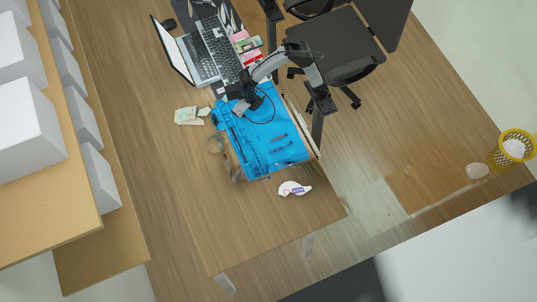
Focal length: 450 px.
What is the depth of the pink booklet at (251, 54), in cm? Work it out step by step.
Actual size ~ 10.4 cm
Opposite edges: (241, 60), (259, 51)
Apparent size = sqrt((259 - 241)**2 + (60 - 51)**2) = 20 px
Depth = focal length * actual size / apparent size = 450 * 10.4 / 20 = 234.0 cm
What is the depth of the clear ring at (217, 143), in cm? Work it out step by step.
Actual size ~ 11.2 cm
Opposite edges: (204, 143), (229, 143)
Apparent size = 229 - 204 = 25 px
Depth = focal length * actual size / apparent size = 450 * 11.2 / 25 = 201.6 cm
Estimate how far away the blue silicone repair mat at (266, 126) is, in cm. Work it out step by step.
Actual size ~ 30.4 cm
Opposite edges: (232, 145), (289, 115)
Apparent size = sqrt((289 - 232)**2 + (145 - 115)**2) = 64 px
Depth = focal length * actual size / apparent size = 450 * 30.4 / 64 = 213.8 cm
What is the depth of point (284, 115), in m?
2.14
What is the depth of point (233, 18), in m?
2.39
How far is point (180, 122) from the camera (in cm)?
214.8
